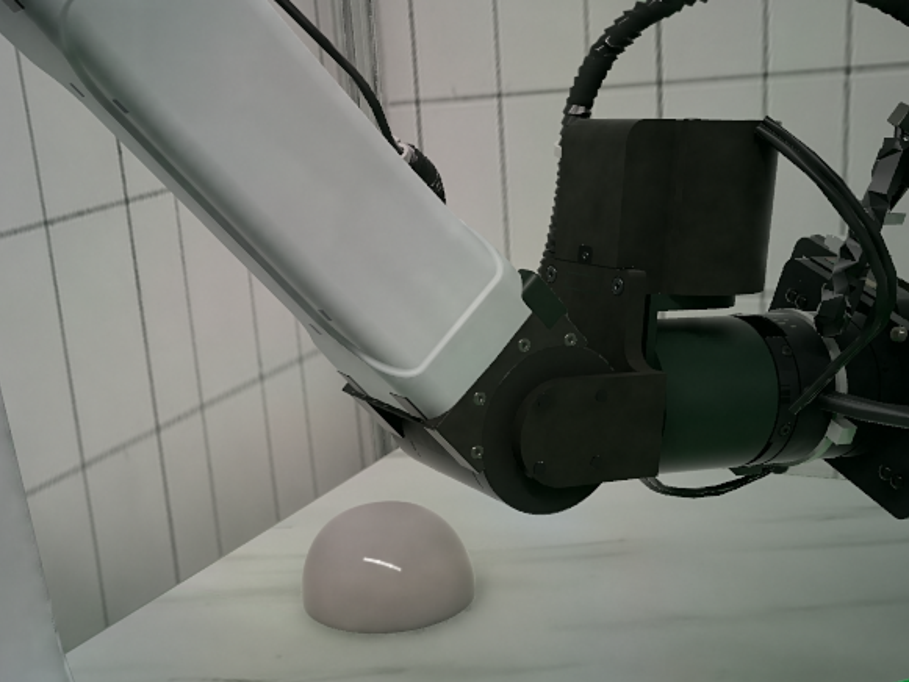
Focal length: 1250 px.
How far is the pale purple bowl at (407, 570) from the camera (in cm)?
79.9
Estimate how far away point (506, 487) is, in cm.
39.9
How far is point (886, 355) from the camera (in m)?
0.46
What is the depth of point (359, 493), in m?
1.02
